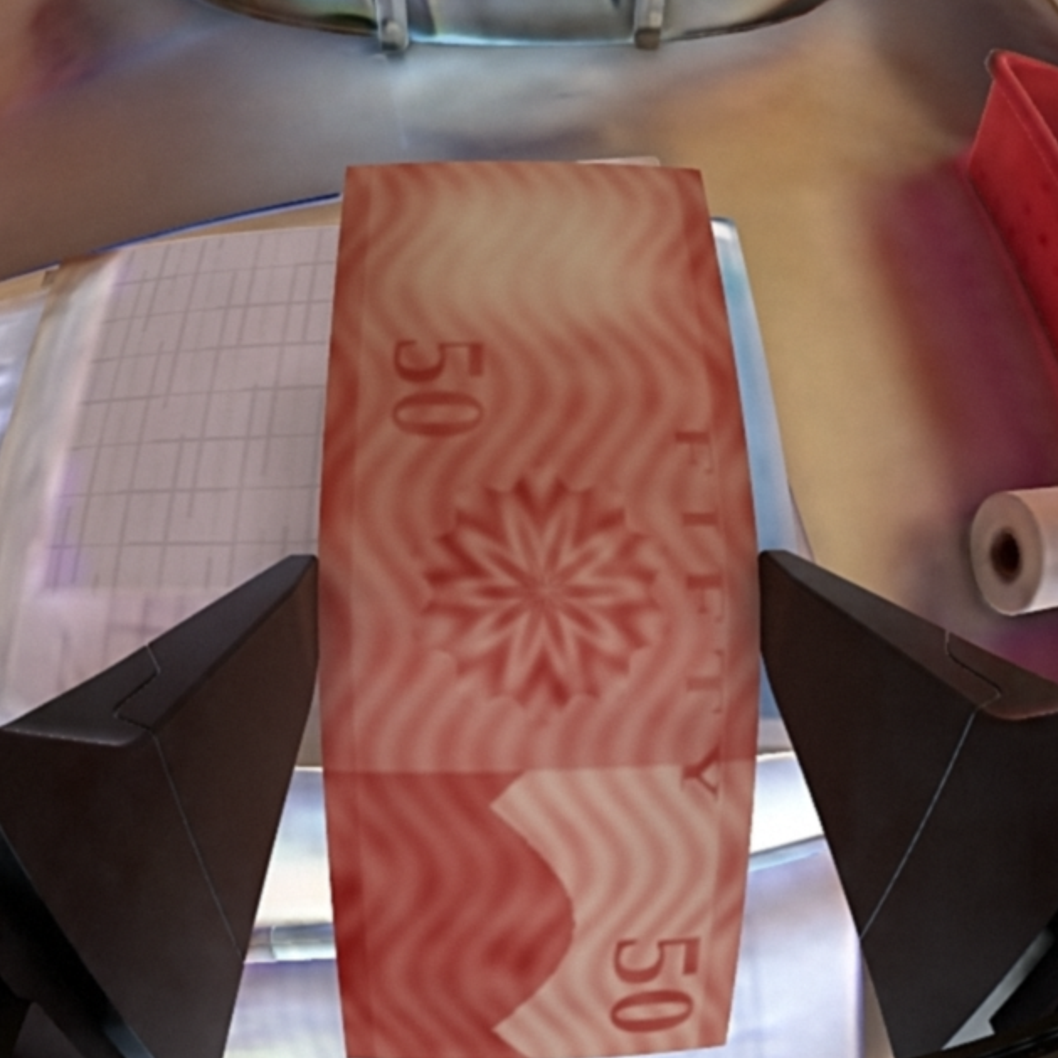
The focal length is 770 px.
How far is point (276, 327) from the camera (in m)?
0.194
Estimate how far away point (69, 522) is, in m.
0.176
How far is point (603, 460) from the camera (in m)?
0.112
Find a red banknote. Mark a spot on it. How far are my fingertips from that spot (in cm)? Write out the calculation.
Where the fingertips would meet: at (533, 585), depth ≈ 11.2 cm
Red banknote: at (581, 799), depth ≈ 10.8 cm
Forward = object depth − fingertip depth = 10.8 − 11.2 = -0.4 cm
Right of the fingertips ≈ 0.7 cm
Down from the fingertips ≈ 3.1 cm
Total distance = √(forward² + right² + down²) = √((-0.4)² + 0.7² + 3.1²) = 3.2 cm
